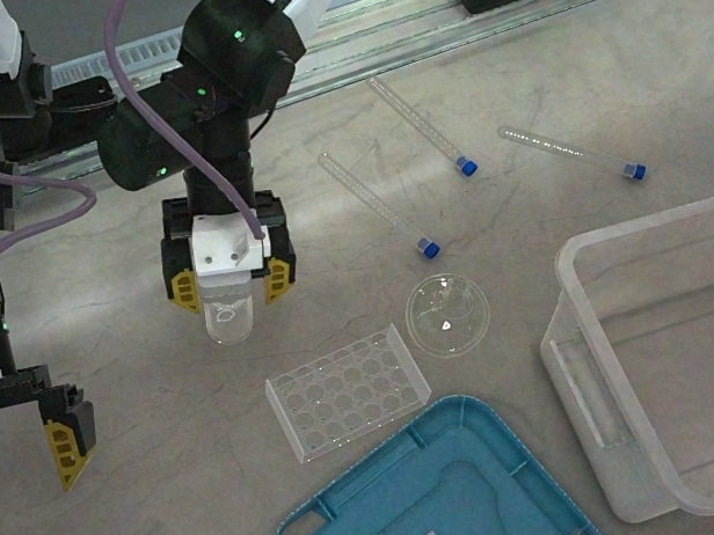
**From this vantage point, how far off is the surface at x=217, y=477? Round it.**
approx. 85cm

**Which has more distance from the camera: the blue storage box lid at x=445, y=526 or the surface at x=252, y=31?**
the blue storage box lid at x=445, y=526

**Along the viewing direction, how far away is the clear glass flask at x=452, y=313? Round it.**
approx. 86cm

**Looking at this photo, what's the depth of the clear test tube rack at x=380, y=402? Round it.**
approx. 86cm

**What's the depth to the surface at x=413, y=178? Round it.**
approx. 101cm

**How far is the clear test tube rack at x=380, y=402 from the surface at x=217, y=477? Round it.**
approx. 16cm

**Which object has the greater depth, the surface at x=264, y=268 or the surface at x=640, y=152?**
the surface at x=640, y=152

